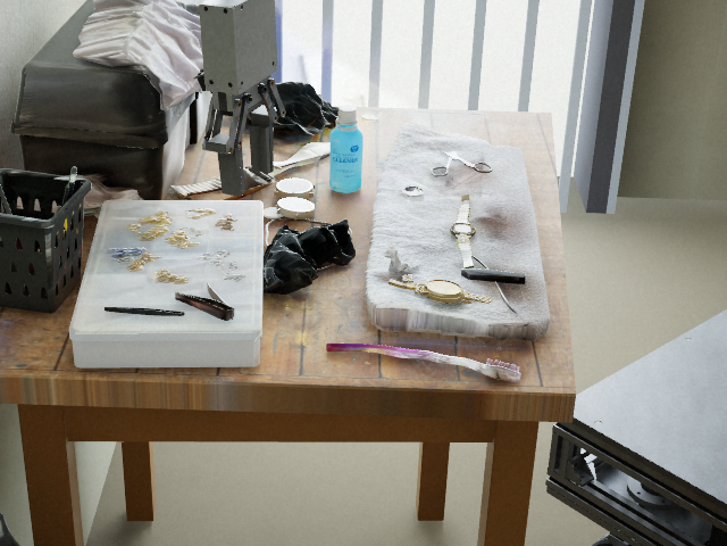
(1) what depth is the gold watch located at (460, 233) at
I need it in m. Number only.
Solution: 1.45
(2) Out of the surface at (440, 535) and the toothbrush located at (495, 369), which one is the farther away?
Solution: surface at (440, 535)
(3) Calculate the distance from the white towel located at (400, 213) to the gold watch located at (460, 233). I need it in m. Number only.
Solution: 0.09
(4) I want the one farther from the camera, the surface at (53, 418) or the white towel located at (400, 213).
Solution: white towel located at (400, 213)
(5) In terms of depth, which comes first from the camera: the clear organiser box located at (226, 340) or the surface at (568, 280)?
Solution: clear organiser box located at (226, 340)
